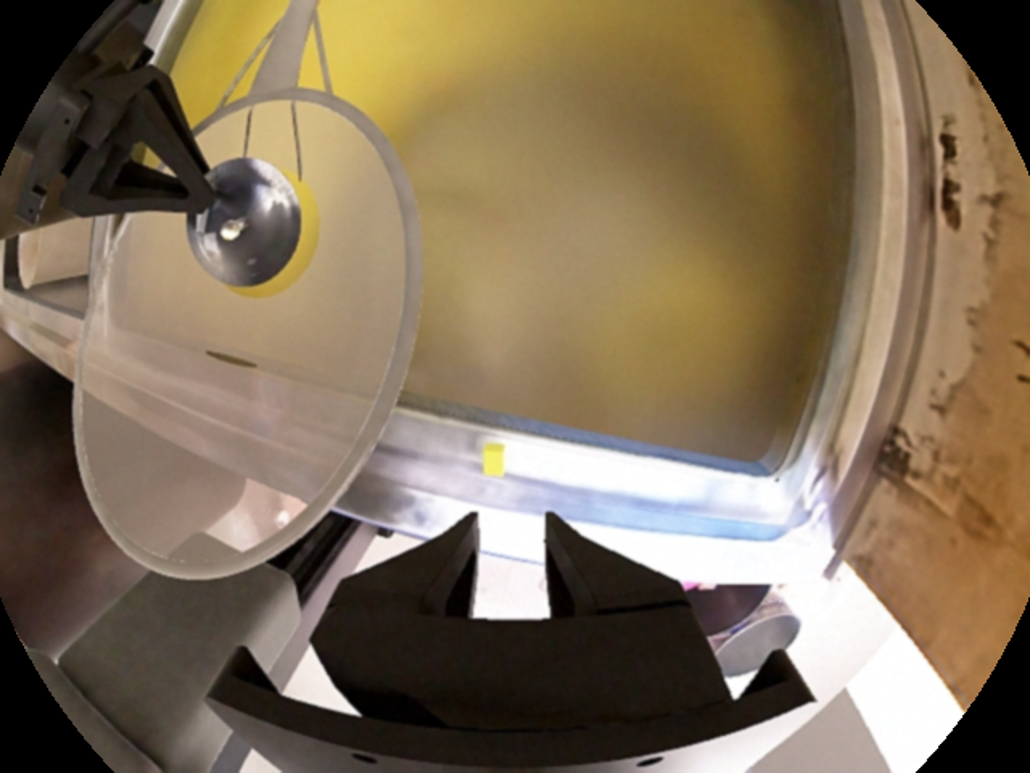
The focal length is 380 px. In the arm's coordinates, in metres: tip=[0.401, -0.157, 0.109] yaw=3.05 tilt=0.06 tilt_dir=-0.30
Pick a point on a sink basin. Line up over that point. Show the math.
Sink basin: at (803, 390)
Spot straight below the gripper: (519, 465)
Error right in the picture ≈ 0.160 m
Error up in the picture ≈ 0.039 m
Picture right, in the arm's axes = (cos(yaw), sin(yaw)) = (cos(3.05), sin(3.05)) = (-0.996, 0.091)
Picture up, in the arm's axes = (-sin(yaw), cos(yaw)) = (-0.091, -0.996)
Move = error right × picture right + error up × picture up = 0.160 × (-0.996, 0.091) + 0.039 × (-0.091, -0.996) = (-0.163, -0.024) m
New position = tip + move = (0.401, -0.157) + (-0.163, -0.024) = (0.238, -0.181) m
Length of the move = √((-0.163)² + (-0.024)²) = 0.165 m
Lined up before the move (within 0.02 m)? 0.165 ≥ 0.02, so no
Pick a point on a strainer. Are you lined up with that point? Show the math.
Strainer: at (269, 467)
Spot straight below the gripper: (519, 465)
Error right in the picture ≈ -0.118 m
Error up in the picture ≈ 0.009 m
Picture right, in the arm's axes = (cos(yaw), sin(yaw)) = (cos(3.05), sin(3.05)) = (-0.996, 0.091)
Picture up, in the arm's axes = (-sin(yaw), cos(yaw)) = (-0.091, -0.996)
Move = error right × picture right + error up × picture up = -0.118 × (-0.996, 0.091) + 0.009 × (-0.091, -0.996) = (0.117, -0.020) m
New position = tip + move = (0.401, -0.157) + (0.117, -0.020) = (0.518, -0.177) m
Length of the move = √(0.117² + (-0.020)²) = 0.119 m
Lined up (within 0.02 m)? 0.119 ≥ 0.02, so no
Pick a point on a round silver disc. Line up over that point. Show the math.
Round silver disc: at (243, 252)
Spot straight below the gripper: (519, 465)
Error right in the picture ≈ -0.160 m
Error up in the picture ≈ 0.118 m
Picture right, in the arm's axes = (cos(yaw), sin(yaw)) = (cos(3.05), sin(3.05)) = (-0.996, 0.091)
Picture up, in the arm's axes = (-sin(yaw), cos(yaw)) = (-0.091, -0.996)
Move = error right × picture right + error up × picture up = -0.160 × (-0.996, 0.091) + 0.118 × (-0.091, -0.996) = (0.149, -0.132) m
New position = tip + move = (0.401, -0.157) + (0.149, -0.132) = (0.550, -0.289) m
Length of the move = √(0.149² + (-0.132)²) = 0.199 m
Lined up before the move (within 0.02 m)? 0.199 ≥ 0.02, so no
